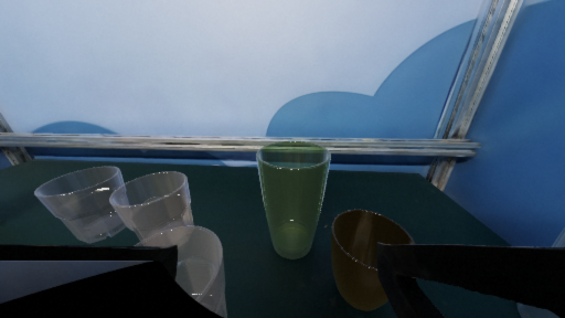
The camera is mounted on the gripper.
Determine whether the tall green glass at pixel (289, 189) is located at a distance greater than 80mm from the camera.
yes
Depth comparison between the clear glass at pixel (67, 198) and the surface at (493, 67): which is farther? Answer in a sentence.
When the clear glass at pixel (67, 198) and the surface at (493, 67) are compared by camera distance, the farther is the surface at (493, 67).
Figure out whether the surface at (489, 152) or the surface at (561, 36) is nearer the camera. Answer in a sentence.
From the camera's viewpoint, the closer of the surface at (561, 36) and the surface at (489, 152) is the surface at (561, 36).
Looking at this photo, what's the depth of the surface at (278, 126)? Tell me briefly.
From the lens, the surface at (278, 126) is about 436mm away.
